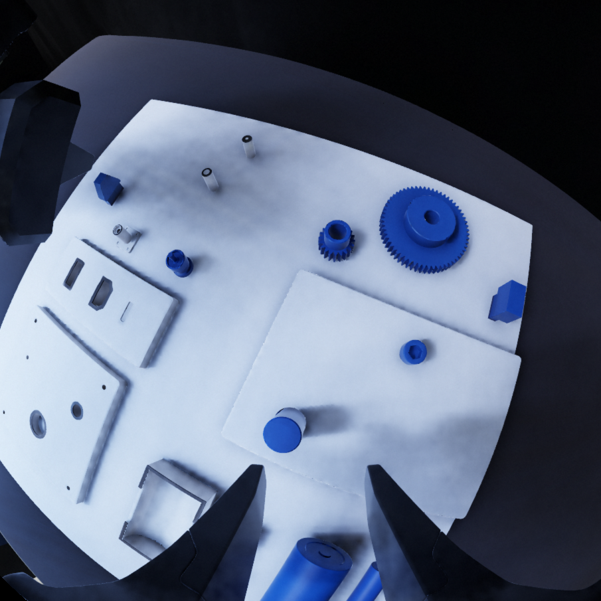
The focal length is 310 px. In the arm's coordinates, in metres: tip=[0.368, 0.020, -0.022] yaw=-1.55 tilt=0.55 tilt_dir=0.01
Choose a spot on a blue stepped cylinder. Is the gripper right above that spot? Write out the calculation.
Blue stepped cylinder: pixel (176, 256)
Spot straight below the gripper: (315, 440)
Gap right in the image ≈ -0.088 m
Gap up in the image ≈ 0.104 m
Image right, in the arm's axes = (cos(yaw), sin(yaw)) = (cos(-1.55), sin(-1.55)) = (0.021, -1.000)
Image up, in the arm's axes = (-sin(yaw), cos(yaw)) = (1.000, 0.021)
Move = gap right × image right + gap up × image up = -0.088 × (0.021, -1.000) + 0.104 × (1.000, 0.021) = (0.102, 0.090) m
New position = tip + move = (0.368, 0.020) + (0.102, 0.090) = (0.470, 0.110) m
Length of the move = √(0.102² + 0.090²) = 0.136 m
Lined up (within 0.02 m)? 0.136 ≥ 0.02, so no
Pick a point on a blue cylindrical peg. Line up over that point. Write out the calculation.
Blue cylindrical peg: pixel (285, 439)
Spot straight below the gripper: (315, 440)
Gap right in the image ≈ -0.013 m
Gap up in the image ≈ 0.007 m
Image right, in the arm's axes = (cos(yaw), sin(yaw)) = (cos(-1.55), sin(-1.55)) = (0.021, -1.000)
Image up, in the arm's axes = (-sin(yaw), cos(yaw)) = (1.000, 0.021)
Move = gap right × image right + gap up × image up = -0.013 × (0.021, -1.000) + 0.007 × (1.000, 0.021) = (0.007, 0.013) m
New position = tip + move = (0.368, 0.020) + (0.007, 0.013) = (0.375, 0.033) m
Length of the move = √(0.007² + 0.013²) = 0.015 m
Lined up before the move (within 0.02 m)? 0.015 < 0.02, so yes
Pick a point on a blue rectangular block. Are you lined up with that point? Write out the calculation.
Blue rectangular block: pixel (510, 301)
Spot straight below the gripper: (315, 440)
Gap right in the image ≈ 0.114 m
Gap up in the image ≈ 0.070 m
Image right, in the arm's axes = (cos(yaw), sin(yaw)) = (cos(-1.55), sin(-1.55)) = (0.021, -1.000)
Image up, in the arm's axes = (-sin(yaw), cos(yaw)) = (1.000, 0.021)
Move = gap right × image right + gap up × image up = 0.114 × (0.021, -1.000) + 0.070 × (1.000, 0.021) = (0.072, -0.113) m
New position = tip + move = (0.368, 0.020) + (0.072, -0.113) = (0.440, -0.093) m
Length of the move = √(0.072² + (-0.113)²) = 0.134 m
Lined up (within 0.02 m)? 0.134 ≥ 0.02, so no
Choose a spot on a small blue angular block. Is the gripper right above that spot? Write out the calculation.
Small blue angular block: pixel (109, 194)
Spot straight below the gripper: (315, 440)
Gap right in the image ≈ -0.164 m
Gap up in the image ≈ 0.159 m
Image right, in the arm's axes = (cos(yaw), sin(yaw)) = (cos(-1.55), sin(-1.55)) = (0.021, -1.000)
Image up, in the arm's axes = (-sin(yaw), cos(yaw)) = (1.000, 0.021)
Move = gap right × image right + gap up × image up = -0.164 × (0.021, -1.000) + 0.159 × (1.000, 0.021) = (0.156, 0.167) m
New position = tip + move = (0.368, 0.020) + (0.156, 0.167) = (0.524, 0.187) m
Length of the move = √(0.156² + 0.167²) = 0.229 m
Lined up (within 0.02 m)? 0.229 ≥ 0.02, so no
